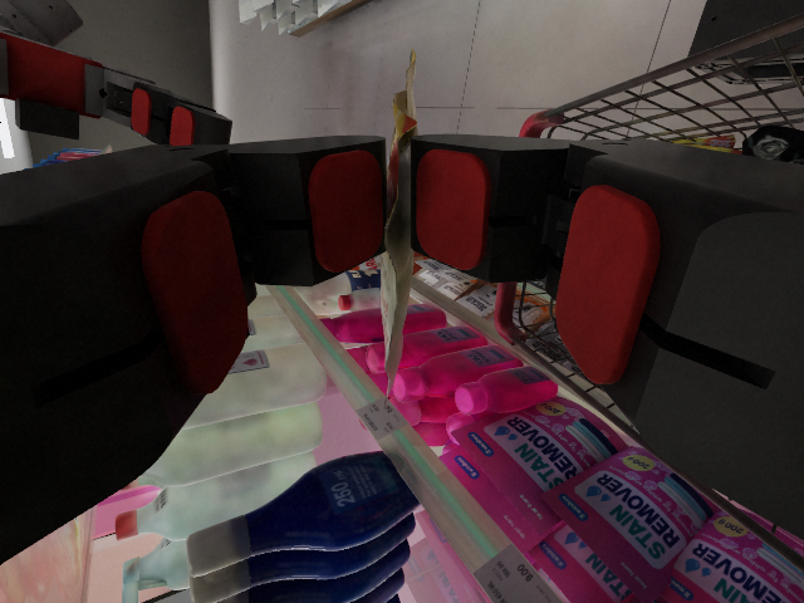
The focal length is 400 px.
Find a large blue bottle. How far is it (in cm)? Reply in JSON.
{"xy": [351, 509], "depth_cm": 32.7}
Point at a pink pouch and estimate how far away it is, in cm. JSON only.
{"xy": [535, 454], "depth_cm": 49.8}
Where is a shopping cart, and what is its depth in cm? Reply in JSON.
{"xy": [545, 121], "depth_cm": 52.2}
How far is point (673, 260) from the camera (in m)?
0.056
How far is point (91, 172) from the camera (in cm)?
7.1
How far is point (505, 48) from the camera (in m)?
1.515
